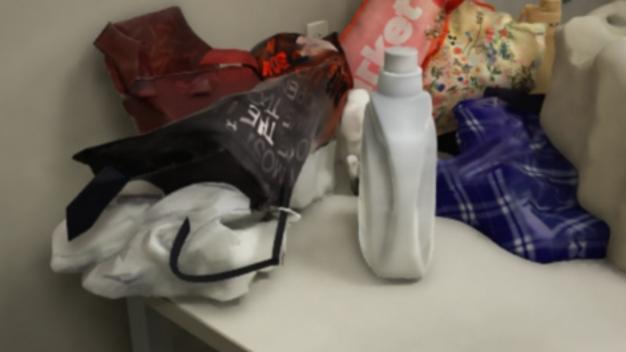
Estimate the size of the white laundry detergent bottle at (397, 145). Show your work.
Actual size ≈ 27.1 cm
Edges: (394, 277), (400, 74)
Size in the image = √((400 − 394)² + (277 − 74)²) = 203 px
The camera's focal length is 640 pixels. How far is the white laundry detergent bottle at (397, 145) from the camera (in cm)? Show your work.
Distance = focal length × actual size ÷ size in the image = 640 × 27.1 ÷ 203 = 85.4 cm
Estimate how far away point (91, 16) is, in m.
0.970
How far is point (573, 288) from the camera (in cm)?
84.9
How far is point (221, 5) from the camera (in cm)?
116.7
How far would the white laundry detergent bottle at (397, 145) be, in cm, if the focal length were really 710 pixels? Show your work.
Distance = focal length × actual size ÷ size in the image = 710 × 27.1 ÷ 203 = 94.8 cm
